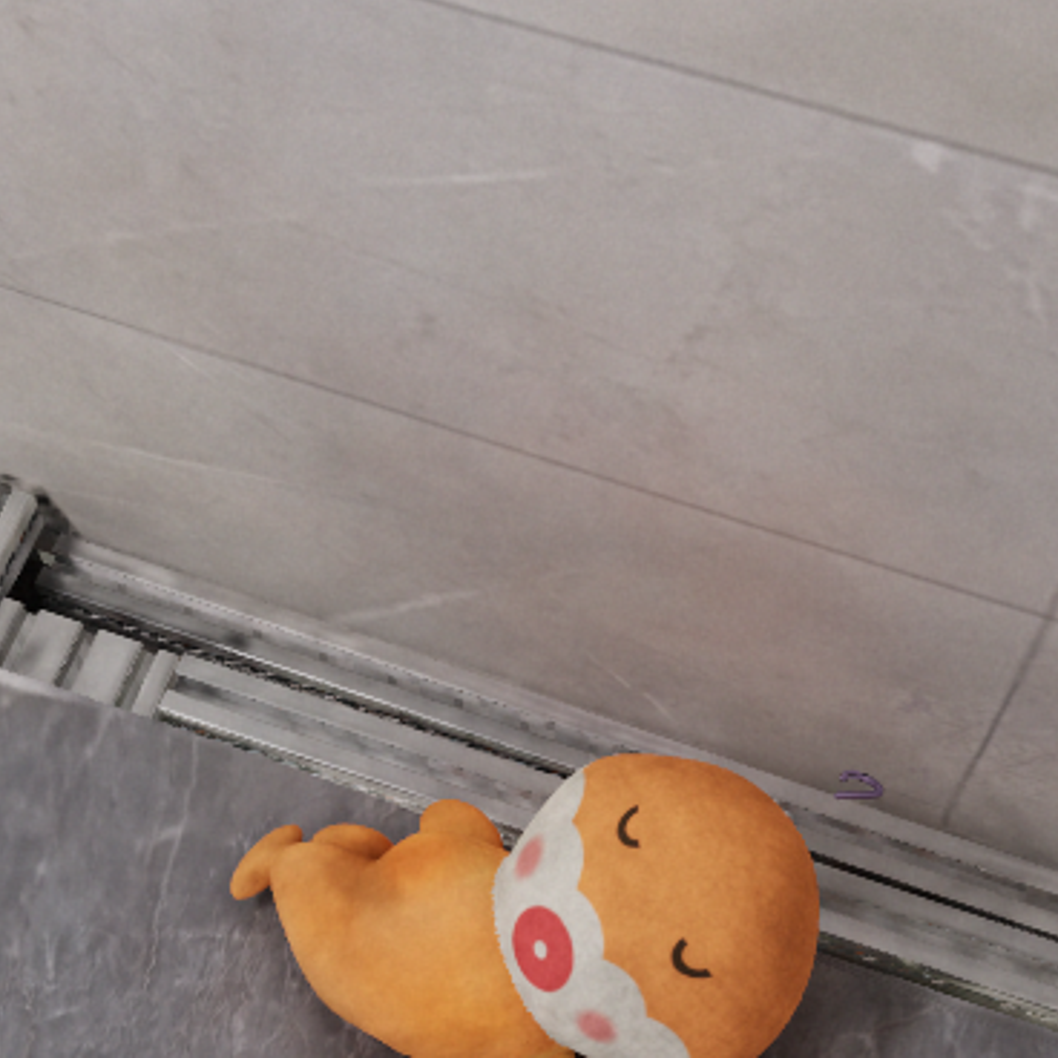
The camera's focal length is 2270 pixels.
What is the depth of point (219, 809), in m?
0.978
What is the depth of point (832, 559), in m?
0.859
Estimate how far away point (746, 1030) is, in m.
0.869
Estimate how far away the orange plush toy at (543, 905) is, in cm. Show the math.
Real span ≈ 21.8 cm
Endpoints: (276, 905), (818, 905)
Span in pixels = 818 - 276 = 542 px
Distance from the camera = focal length × real span / span in pixels = 2270 × 21.8 / 542 = 91.3 cm
